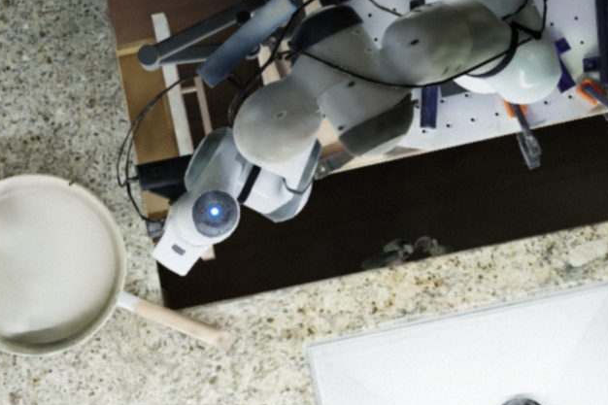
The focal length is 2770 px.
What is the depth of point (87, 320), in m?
4.385
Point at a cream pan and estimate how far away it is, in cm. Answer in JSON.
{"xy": [53, 290], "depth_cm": 439.1}
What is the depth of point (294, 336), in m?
4.383
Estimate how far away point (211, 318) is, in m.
4.388
